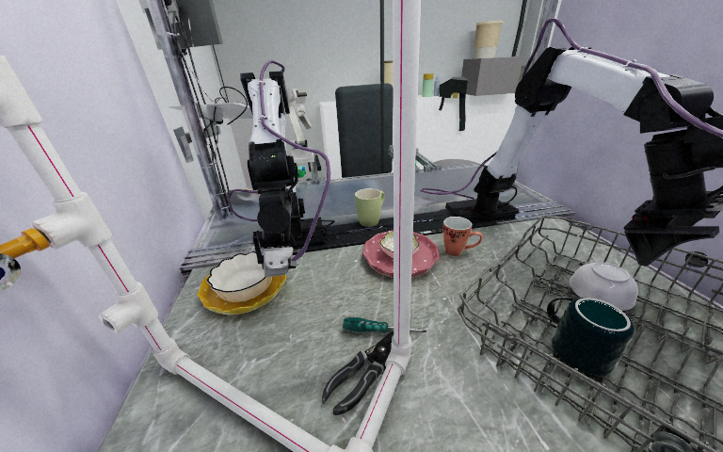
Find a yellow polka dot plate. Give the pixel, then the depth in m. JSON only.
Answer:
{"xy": [222, 306], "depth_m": 0.613}

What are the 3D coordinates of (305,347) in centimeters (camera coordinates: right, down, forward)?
(-10.4, 22.5, 53.0)

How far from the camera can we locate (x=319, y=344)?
534mm

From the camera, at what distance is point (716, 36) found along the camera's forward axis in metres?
0.573

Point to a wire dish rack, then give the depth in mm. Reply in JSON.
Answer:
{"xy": [672, 437], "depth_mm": 307}

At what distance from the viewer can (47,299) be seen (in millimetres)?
403

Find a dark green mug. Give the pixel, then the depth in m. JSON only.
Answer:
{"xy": [594, 333], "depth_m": 0.419}

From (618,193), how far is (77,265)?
1.234 meters

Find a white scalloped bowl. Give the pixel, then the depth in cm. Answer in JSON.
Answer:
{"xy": [234, 286], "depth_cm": 65.5}

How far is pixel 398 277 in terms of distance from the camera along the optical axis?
0.399 metres

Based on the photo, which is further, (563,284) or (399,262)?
(563,284)

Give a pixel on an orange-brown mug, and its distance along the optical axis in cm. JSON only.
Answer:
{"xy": [453, 225], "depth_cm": 76.7}

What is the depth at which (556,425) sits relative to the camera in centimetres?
40.1

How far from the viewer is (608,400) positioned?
42.6 centimetres

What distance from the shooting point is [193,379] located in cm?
45.7

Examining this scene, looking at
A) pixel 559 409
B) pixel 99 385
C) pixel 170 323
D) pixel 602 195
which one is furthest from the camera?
pixel 602 195

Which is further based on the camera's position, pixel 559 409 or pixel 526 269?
pixel 526 269

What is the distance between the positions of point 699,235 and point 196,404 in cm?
80.1

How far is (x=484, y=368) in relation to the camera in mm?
478

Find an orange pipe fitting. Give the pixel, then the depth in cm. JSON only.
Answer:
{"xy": [28, 243], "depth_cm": 31.7}

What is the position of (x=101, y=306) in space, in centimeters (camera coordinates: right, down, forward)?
(-45.1, 14.0, 49.3)

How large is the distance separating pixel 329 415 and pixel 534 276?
519 mm

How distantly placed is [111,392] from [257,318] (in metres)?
0.250
